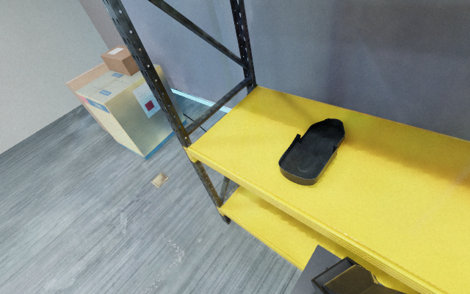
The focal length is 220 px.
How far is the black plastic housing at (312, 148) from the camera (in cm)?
77.5
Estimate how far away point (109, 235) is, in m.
1.617
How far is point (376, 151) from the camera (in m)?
0.739
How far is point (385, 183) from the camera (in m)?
0.660
